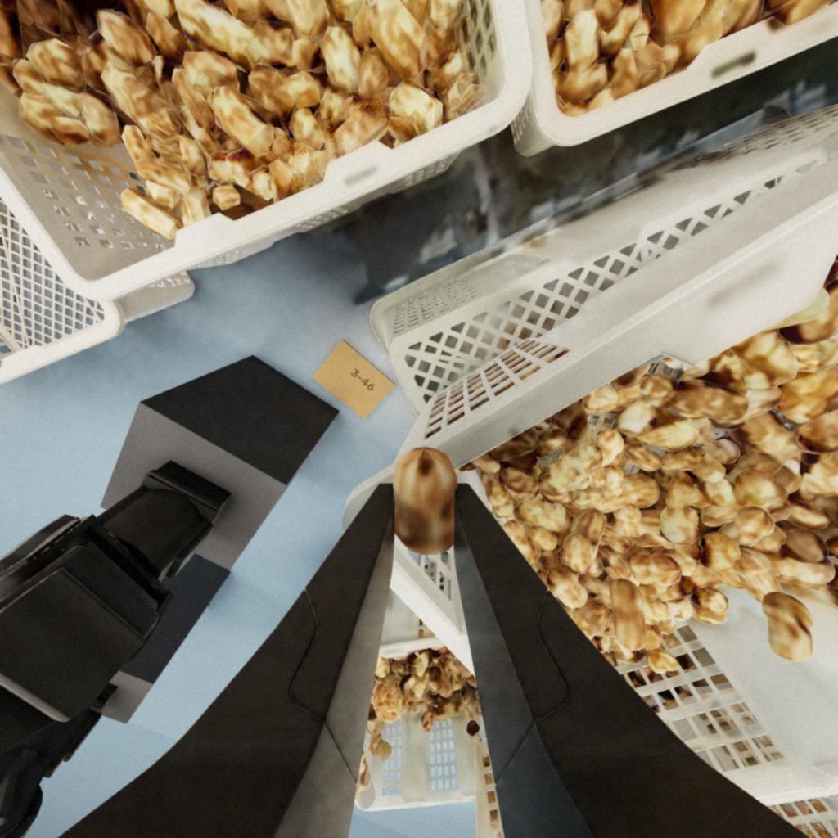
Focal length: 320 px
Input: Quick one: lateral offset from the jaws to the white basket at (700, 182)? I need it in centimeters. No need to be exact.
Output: right: 22 centimeters
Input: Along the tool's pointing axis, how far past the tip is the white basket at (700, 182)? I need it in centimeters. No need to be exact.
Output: about 25 centimeters
